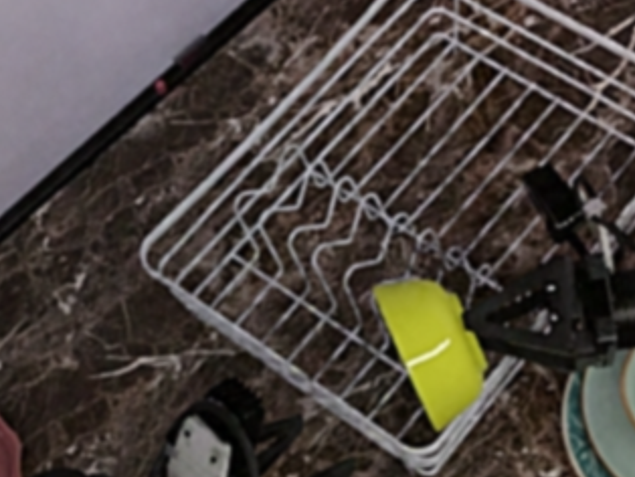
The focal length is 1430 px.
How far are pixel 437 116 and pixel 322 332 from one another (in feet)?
0.809

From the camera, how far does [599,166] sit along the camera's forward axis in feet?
4.260

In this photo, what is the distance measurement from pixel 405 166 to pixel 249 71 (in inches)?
7.61

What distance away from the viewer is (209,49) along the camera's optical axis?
1.460 metres

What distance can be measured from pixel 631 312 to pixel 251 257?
0.430m

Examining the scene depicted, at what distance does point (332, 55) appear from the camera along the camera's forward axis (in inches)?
49.70

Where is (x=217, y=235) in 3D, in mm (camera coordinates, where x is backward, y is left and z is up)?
(-1256, 87, 2)

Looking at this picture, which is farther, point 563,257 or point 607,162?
point 607,162

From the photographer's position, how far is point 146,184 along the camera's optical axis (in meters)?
1.359

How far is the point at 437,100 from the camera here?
1.329 meters

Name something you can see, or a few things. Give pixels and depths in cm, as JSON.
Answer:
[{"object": "lime green container", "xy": [433, 320], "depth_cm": 97.3}, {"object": "white wire dish rack", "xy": [399, 449], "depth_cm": 110.1}]

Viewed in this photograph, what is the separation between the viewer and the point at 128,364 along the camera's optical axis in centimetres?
126.5

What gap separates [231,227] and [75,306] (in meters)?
0.157

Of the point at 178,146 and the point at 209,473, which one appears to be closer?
the point at 209,473

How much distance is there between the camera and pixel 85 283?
1.313 m

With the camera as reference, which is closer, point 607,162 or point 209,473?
point 209,473

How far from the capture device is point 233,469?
83.7 cm

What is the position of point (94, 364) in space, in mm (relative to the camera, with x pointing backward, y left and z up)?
(-1270, 196, -112)
